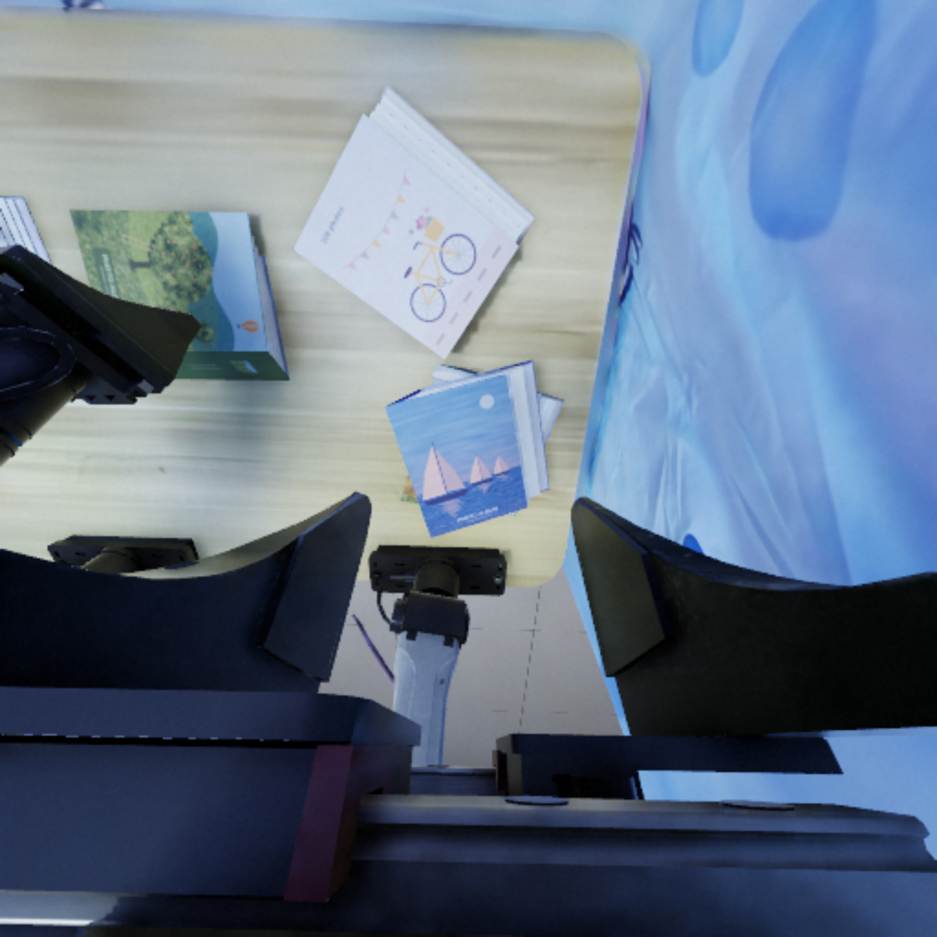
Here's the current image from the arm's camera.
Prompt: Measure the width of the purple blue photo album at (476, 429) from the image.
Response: 17.3 cm

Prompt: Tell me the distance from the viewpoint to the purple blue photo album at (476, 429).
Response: 39.0 cm

